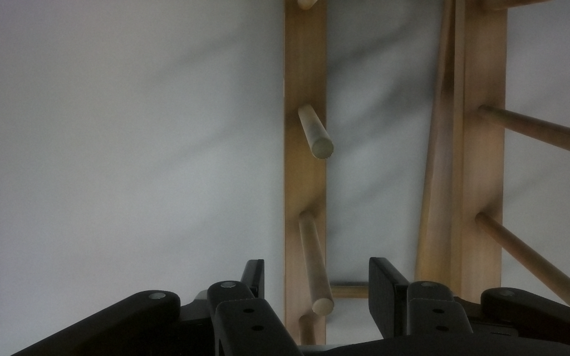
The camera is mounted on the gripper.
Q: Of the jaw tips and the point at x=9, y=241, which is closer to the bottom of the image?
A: the jaw tips
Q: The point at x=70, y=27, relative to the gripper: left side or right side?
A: left
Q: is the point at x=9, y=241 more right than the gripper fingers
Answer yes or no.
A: no
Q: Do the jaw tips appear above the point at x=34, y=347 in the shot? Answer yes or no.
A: yes
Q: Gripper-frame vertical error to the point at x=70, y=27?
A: 129 millimetres up
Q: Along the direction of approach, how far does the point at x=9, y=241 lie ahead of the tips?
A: about 140 millimetres
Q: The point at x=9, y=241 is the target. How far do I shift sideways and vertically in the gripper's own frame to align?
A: 215 millimetres to the left, 14 millimetres down
